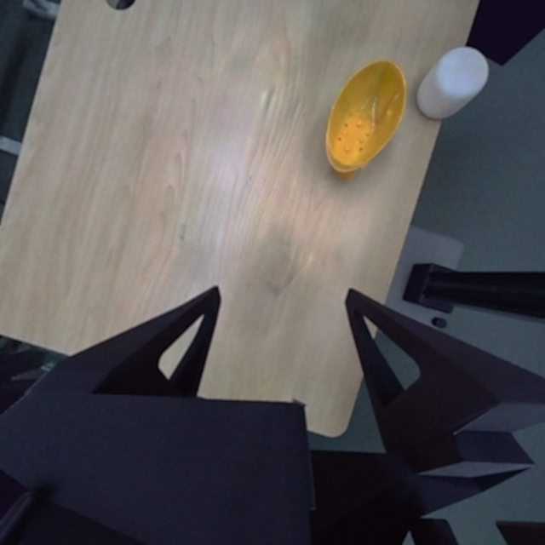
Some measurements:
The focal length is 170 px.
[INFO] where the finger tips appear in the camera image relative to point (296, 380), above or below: Above
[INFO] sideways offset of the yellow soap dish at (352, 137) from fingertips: Right 9.3 centimeters
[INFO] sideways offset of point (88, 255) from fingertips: Left 29.2 centimeters
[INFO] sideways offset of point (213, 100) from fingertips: Left 10.5 centimeters
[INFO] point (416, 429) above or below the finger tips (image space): Below
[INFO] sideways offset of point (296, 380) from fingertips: Right 2.9 centimeters
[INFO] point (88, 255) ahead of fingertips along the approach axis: 12.7 centimeters
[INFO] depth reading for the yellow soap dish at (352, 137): 22.6 centimeters
